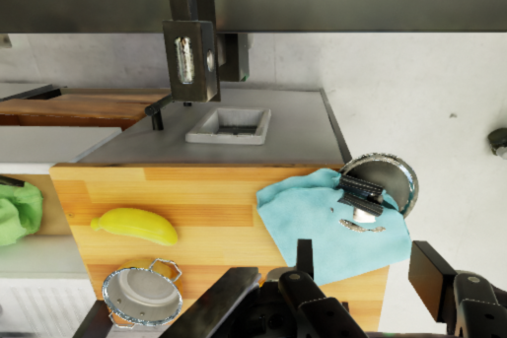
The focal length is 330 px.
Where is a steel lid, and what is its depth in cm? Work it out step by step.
Pixel: (398, 187)
Opposite edges: (347, 162), (418, 196)
Apparent span = sqrt((418 - 347)**2 + (196 - 162)**2) = 79 px
True span ~ 8.9 cm
Distance = focal length * true span / apparent span = 330 * 8.9 / 79 = 37.2 cm
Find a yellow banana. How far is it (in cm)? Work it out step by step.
Pixel: (156, 227)
Opposite edges: (133, 236), (139, 209)
Apparent span = sqrt((139 - 133)**2 + (236 - 209)**2) = 28 px
True span ~ 3.1 cm
Distance = focal length * true span / apparent span = 330 * 3.1 / 28 = 36.5 cm
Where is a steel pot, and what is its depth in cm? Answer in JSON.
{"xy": [152, 296], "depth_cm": 45.3}
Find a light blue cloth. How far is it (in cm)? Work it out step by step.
Pixel: (306, 208)
Opposite edges: (275, 241), (396, 203)
Apparent span = sqrt((396 - 275)**2 + (241 - 203)**2) = 127 px
True span ~ 14.4 cm
Distance = focal length * true span / apparent span = 330 * 14.4 / 127 = 37.4 cm
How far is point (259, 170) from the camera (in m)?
0.364
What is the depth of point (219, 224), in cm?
39.7
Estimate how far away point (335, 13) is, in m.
0.174
